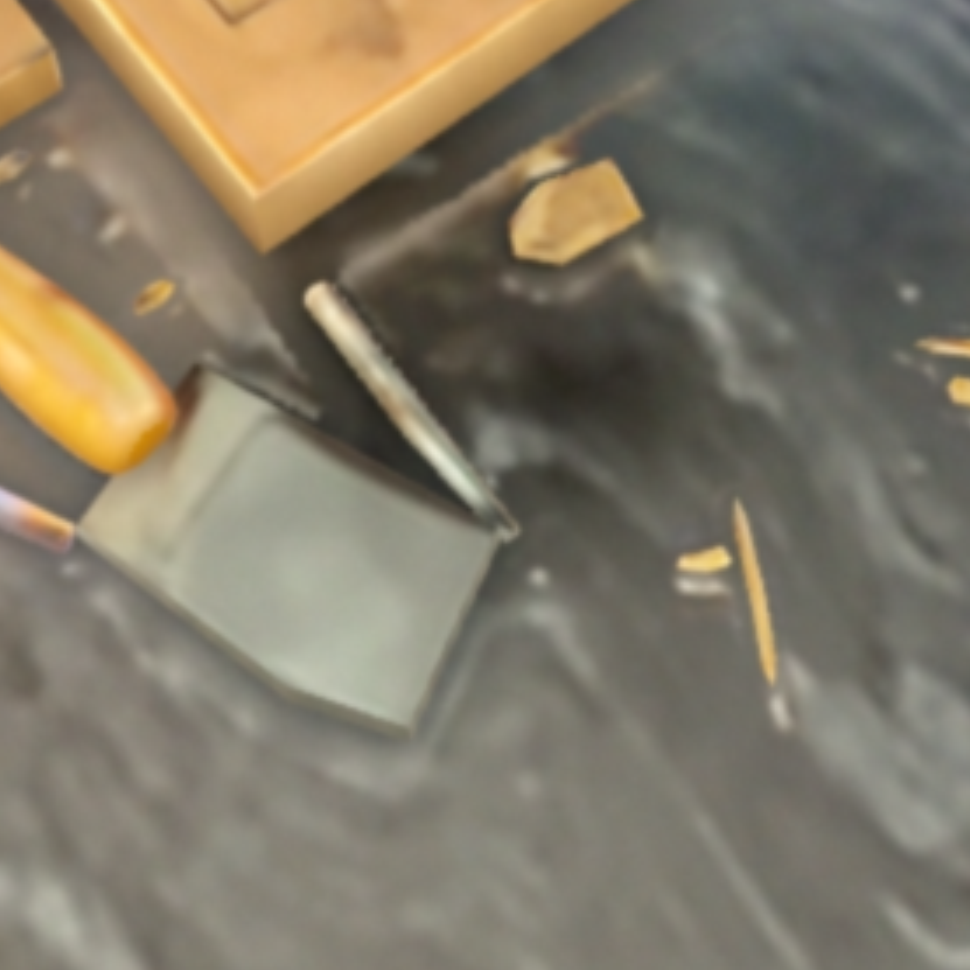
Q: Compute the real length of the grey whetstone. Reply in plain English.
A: Looks like 9.8 centimetres.
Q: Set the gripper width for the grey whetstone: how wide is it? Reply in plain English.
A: roughly 6.5 centimetres
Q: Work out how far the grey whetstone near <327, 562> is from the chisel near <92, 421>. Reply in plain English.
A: Somewhere around 7.1 centimetres.
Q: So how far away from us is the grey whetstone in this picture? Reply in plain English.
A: Maybe 66.2 centimetres.
